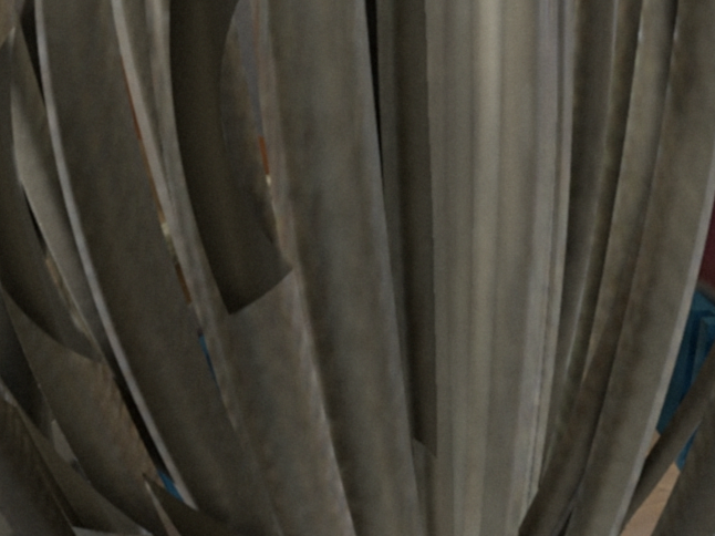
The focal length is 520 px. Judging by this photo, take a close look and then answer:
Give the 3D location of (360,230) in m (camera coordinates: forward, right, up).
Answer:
(0.020, 0.000, 0.001)

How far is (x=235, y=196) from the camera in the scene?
0.02 meters

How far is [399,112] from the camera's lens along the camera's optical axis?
0.065 ft

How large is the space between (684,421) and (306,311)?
0.02 m

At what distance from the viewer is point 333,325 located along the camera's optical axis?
0.069 feet

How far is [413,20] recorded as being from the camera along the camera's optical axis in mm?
18

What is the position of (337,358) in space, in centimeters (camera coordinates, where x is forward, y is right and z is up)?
(2.1, -0.1, -0.4)

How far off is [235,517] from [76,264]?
0.57 inches

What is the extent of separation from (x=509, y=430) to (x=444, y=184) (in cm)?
1.2

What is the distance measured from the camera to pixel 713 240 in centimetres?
34.6

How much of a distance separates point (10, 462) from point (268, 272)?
0.45 inches

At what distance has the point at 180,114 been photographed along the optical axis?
17 mm

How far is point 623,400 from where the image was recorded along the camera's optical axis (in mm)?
24

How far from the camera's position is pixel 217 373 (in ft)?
0.07

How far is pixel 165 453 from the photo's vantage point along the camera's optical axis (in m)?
0.02

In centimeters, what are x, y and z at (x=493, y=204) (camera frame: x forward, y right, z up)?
(1.9, 0.5, 0.3)
